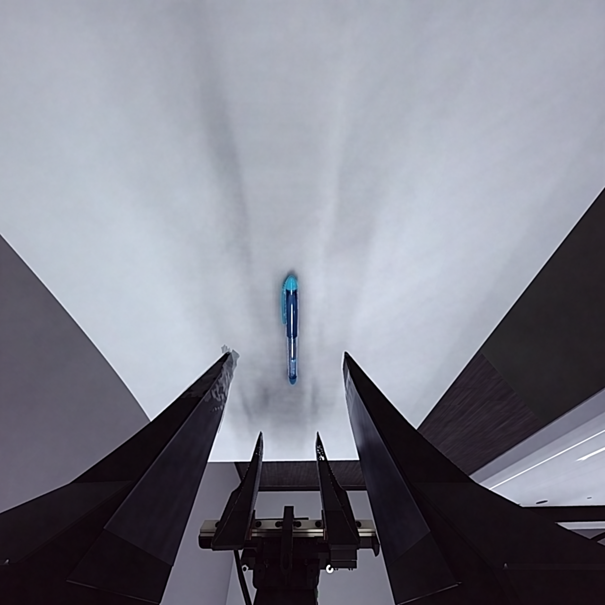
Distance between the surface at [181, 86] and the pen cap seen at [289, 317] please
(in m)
Approx. 0.159 metres
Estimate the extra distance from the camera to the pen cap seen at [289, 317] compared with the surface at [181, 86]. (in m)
Approx. 0.074 metres
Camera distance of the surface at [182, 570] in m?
Approx. 1.081 metres
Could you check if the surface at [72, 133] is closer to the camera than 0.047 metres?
No
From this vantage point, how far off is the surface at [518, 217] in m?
Approx. 0.146 metres
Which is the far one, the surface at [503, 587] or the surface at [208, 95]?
The surface at [208, 95]
